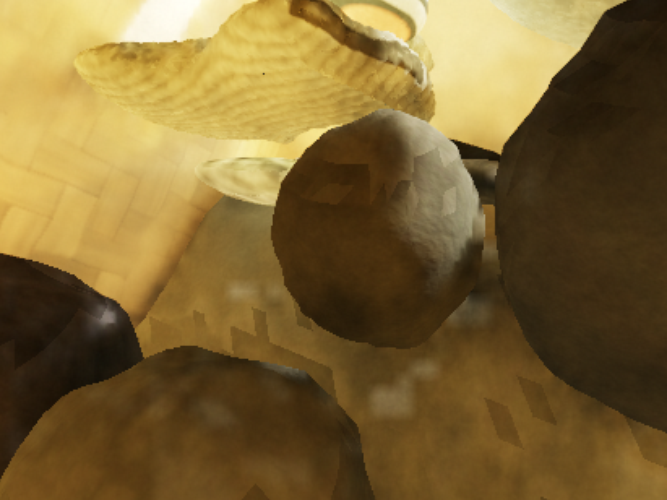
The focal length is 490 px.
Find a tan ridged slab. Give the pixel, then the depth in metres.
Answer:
[341,68], 0.154 metres

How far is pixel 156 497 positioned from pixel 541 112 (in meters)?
0.102

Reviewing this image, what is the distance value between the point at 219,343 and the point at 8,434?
0.106 metres

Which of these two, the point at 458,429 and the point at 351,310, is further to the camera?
the point at 458,429

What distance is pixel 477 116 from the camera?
26.2cm

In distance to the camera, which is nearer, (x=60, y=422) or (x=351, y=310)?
(x=60, y=422)

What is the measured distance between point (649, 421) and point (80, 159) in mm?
247

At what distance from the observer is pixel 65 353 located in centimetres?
15.5

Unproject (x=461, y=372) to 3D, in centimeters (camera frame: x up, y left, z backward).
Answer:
(-4.6, -4.9, -18.3)

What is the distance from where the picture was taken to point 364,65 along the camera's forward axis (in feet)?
0.509

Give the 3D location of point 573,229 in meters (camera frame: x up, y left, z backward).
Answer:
(0.004, -0.047, -0.091)

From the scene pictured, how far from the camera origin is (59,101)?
22.8 cm

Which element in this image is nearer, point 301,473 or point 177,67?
point 301,473

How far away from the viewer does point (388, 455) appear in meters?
0.183

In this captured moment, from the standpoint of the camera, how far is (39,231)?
23.4cm

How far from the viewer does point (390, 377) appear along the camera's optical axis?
0.194 meters

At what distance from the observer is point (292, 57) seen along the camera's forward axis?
15.1 cm

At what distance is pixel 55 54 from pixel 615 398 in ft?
0.815
